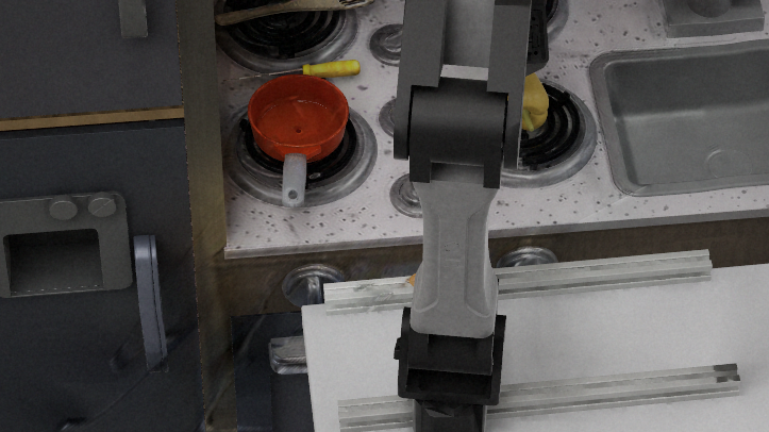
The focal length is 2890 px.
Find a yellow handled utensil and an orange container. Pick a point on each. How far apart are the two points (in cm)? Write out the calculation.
Yellow handled utensil: pixel (324, 71), depth ≈ 266.2 cm
Orange container: pixel (299, 119), depth ≈ 260.6 cm
Gap across the image ≈ 5.2 cm
Depth gap = 266.2 - 260.6 = 5.6 cm
Total distance = sqrt(gap across the image^2 + depth gap^2) = sqrt(5.2^2 + 5.6^2) = 7.6 cm
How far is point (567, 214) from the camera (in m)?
2.572
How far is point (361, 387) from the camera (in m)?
2.388
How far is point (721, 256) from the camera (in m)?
2.634
